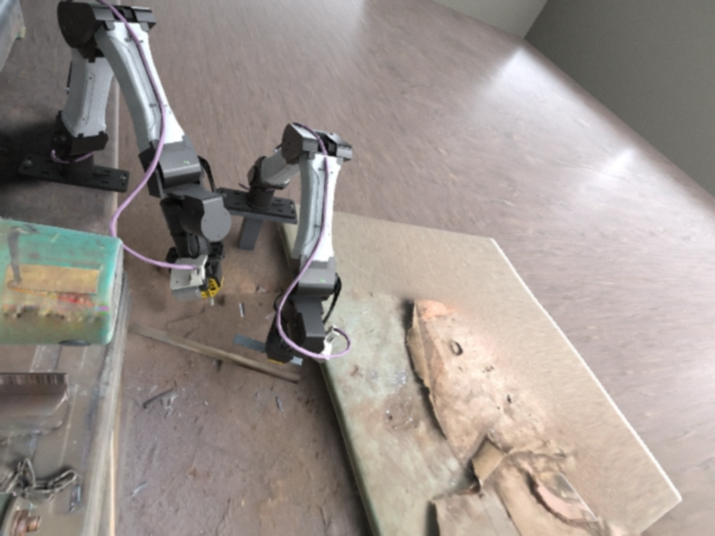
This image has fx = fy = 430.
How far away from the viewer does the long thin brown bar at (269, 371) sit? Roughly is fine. 98 cm
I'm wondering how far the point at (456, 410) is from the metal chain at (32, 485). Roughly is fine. 82 cm
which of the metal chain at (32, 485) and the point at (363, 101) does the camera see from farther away The point at (363, 101)
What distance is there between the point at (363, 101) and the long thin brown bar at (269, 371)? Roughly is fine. 166 cm
